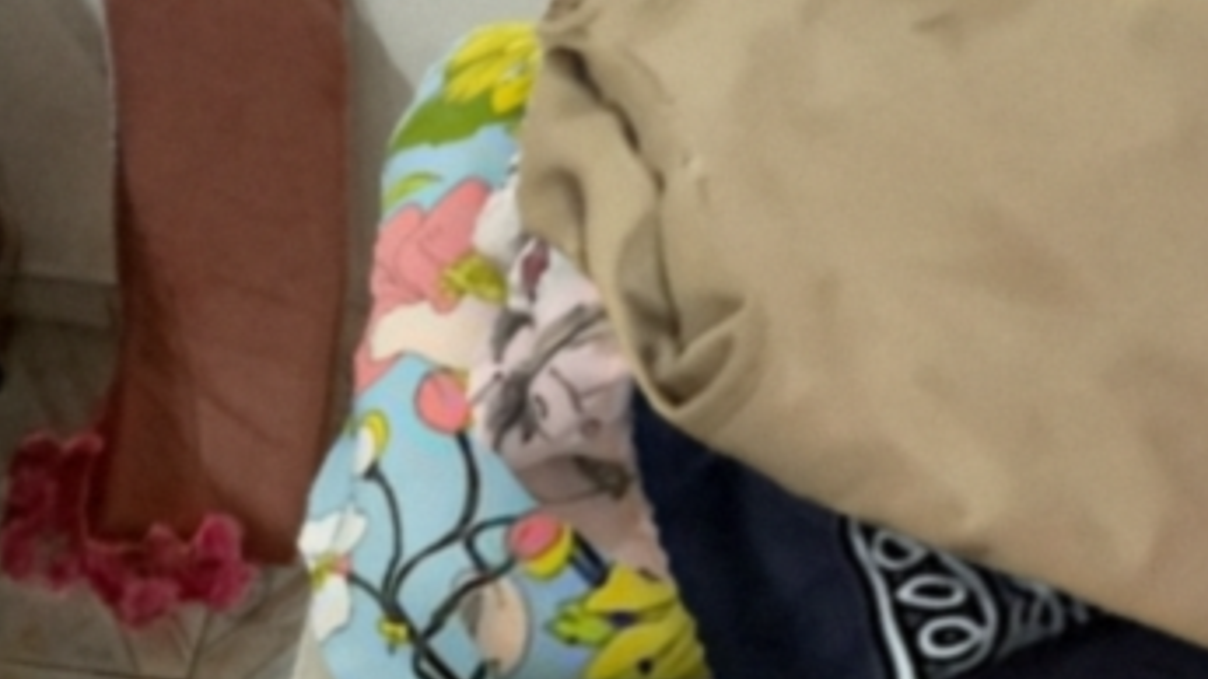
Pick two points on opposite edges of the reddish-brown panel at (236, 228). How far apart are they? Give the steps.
Actual size ~ 24.6 cm
Edges: (112, 225), (349, 232)
Apparent size = sqrt((349 - 112)**2 + (232 - 225)**2) = 237 px
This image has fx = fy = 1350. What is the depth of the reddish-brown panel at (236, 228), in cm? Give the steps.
Depth = focal length * actual size / apparent size = 1350 * 24.6 / 237 = 140.1 cm
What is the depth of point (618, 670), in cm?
27.7
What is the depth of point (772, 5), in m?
0.342
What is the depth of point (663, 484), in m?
0.255
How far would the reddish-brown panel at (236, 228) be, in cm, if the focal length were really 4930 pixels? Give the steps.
Depth = focal length * actual size / apparent size = 4930 * 24.6 / 237 = 511.7 cm
